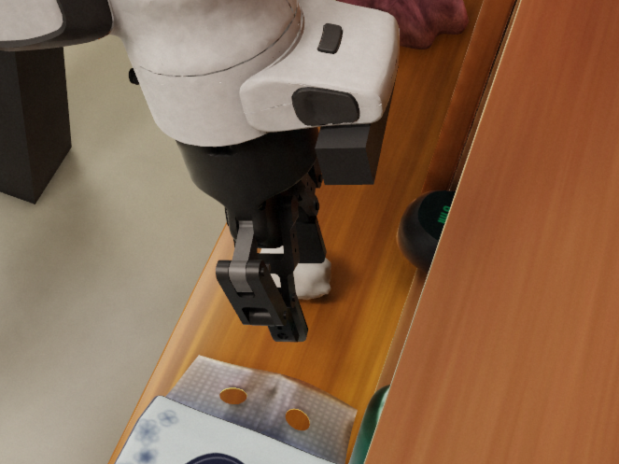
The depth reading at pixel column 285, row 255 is 24.8 inches.
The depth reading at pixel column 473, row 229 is 18.8 inches.
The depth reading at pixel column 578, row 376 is 17.4 inches.
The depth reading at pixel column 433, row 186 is 35.7 inches.
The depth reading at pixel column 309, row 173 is 27.2 inches.
